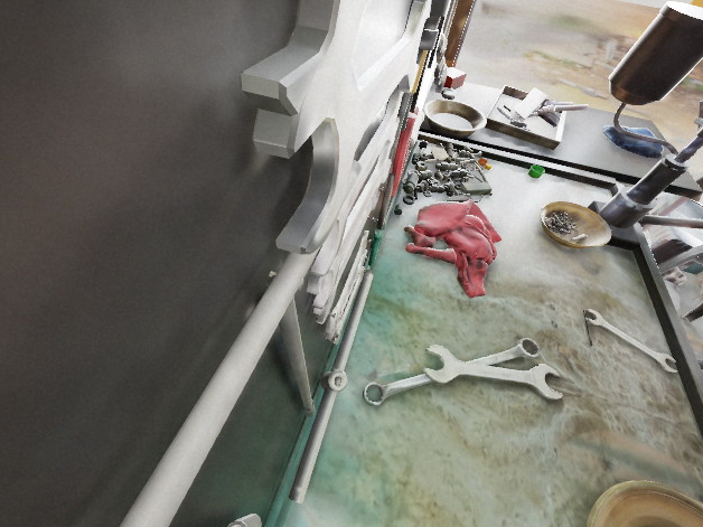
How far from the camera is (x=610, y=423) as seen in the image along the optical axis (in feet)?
1.501

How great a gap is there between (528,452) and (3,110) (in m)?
0.573

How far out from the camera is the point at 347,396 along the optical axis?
1.457 feet

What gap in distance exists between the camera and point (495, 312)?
55.9cm

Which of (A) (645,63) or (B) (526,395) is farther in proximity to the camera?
(A) (645,63)

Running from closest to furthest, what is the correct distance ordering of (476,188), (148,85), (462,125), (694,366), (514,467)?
(148,85) < (514,467) < (694,366) < (476,188) < (462,125)

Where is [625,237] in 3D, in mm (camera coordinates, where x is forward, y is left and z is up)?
(681, -647, 60)

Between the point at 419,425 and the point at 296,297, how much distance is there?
378 mm

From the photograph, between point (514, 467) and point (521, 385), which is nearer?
point (514, 467)

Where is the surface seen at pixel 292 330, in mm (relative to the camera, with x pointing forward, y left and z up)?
(125, 26, -30)

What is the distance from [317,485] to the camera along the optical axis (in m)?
0.377

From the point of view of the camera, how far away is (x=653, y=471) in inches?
16.65

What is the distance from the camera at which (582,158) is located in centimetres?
110.7

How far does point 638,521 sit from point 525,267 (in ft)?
1.365

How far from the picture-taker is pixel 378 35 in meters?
0.152

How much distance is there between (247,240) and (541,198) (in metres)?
0.912

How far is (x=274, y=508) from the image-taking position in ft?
1.132
